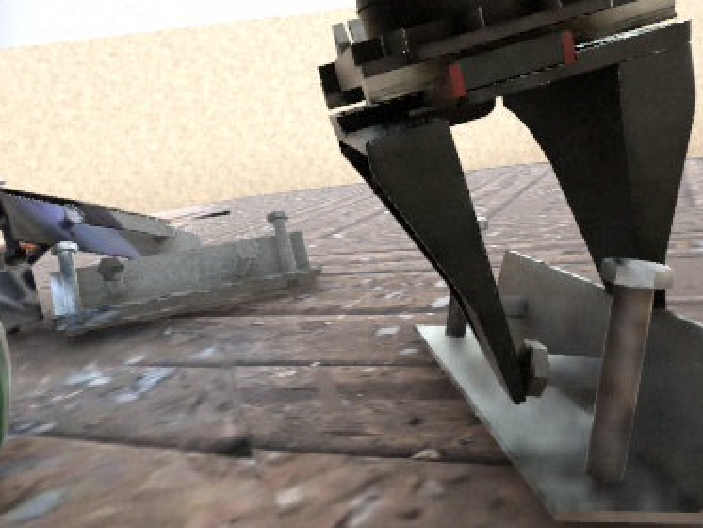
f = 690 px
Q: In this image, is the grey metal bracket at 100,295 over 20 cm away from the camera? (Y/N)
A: Y
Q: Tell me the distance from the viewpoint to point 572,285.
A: 23.0 cm
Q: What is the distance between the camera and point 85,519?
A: 20.4 cm
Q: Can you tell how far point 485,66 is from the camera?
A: 16.5 cm
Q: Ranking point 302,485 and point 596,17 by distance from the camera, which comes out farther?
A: point 302,485
